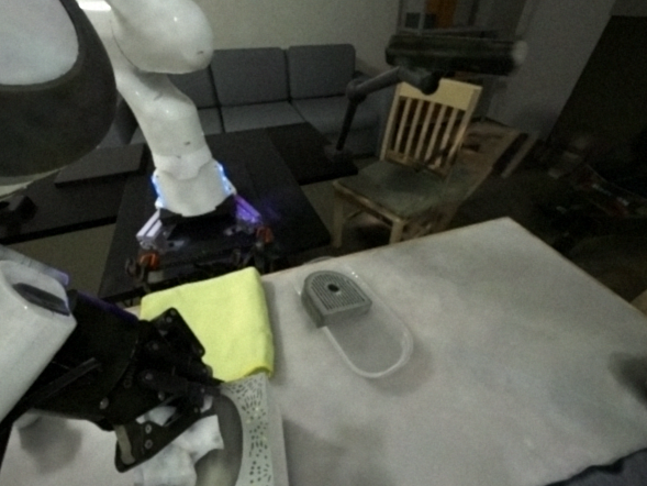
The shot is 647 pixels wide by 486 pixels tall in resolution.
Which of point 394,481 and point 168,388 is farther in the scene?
point 394,481

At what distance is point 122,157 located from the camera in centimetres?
101.0

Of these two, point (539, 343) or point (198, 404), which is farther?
point (539, 343)

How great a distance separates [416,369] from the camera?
0.43 m

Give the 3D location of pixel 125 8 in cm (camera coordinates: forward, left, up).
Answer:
(40.2, 28.0, 33.3)

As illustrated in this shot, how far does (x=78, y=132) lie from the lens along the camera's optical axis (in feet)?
0.42

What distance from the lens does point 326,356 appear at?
1.478 feet

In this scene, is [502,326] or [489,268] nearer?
[502,326]

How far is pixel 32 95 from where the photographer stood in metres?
0.10

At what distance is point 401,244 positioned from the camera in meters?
0.65

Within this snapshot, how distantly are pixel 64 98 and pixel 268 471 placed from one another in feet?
0.93

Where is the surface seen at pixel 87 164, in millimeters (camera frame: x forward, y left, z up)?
(974, 805, 269)

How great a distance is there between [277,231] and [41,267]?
547mm

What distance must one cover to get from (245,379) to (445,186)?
141.6 cm

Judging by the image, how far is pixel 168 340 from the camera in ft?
0.94

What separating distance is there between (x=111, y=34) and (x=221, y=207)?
346mm

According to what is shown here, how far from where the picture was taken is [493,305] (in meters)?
0.52
